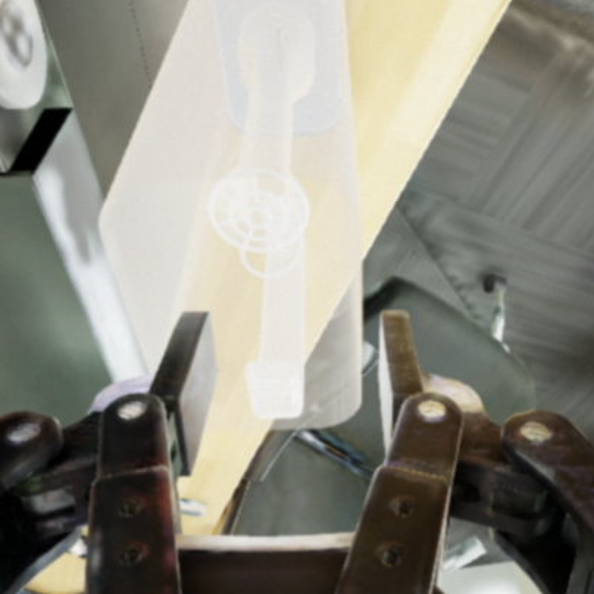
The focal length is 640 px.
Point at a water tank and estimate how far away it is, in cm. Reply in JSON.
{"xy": [219, 124], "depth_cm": 19.7}
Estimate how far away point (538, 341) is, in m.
1.780
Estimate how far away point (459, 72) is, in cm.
46.4
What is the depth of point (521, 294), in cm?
165.3
